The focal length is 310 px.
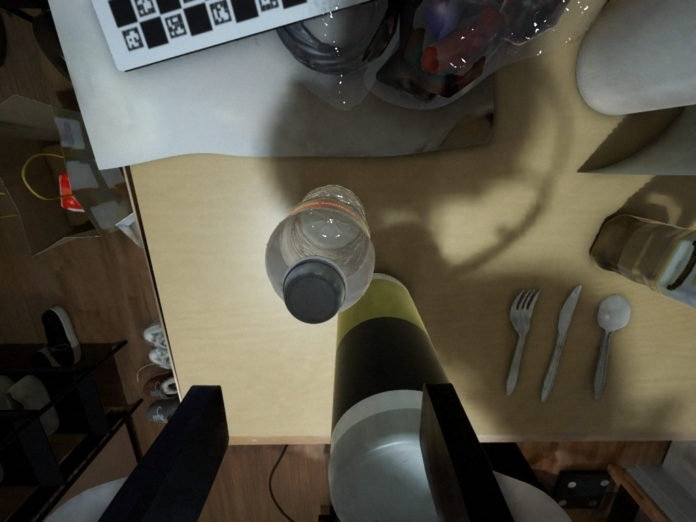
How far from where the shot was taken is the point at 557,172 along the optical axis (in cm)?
31.5

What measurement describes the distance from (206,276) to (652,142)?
0.478 meters

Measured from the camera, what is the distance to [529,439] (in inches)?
16.93

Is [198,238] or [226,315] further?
[226,315]

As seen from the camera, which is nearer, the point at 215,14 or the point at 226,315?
the point at 215,14

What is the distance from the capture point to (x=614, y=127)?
30.2cm

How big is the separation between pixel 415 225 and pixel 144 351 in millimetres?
1363

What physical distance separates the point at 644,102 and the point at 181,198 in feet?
1.376

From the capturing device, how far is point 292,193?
1.054 ft

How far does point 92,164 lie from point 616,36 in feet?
3.211

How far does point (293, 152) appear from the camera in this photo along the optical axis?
0.306 meters

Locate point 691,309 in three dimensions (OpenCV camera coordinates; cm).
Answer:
(40.2, 5.7, 36.4)

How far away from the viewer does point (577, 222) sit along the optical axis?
1.088 ft

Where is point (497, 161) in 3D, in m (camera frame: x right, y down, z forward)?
(0.149, -0.100, 0.312)

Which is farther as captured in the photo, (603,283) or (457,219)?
(603,283)

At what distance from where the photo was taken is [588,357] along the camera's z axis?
38.5cm

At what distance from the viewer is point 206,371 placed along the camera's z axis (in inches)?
15.39
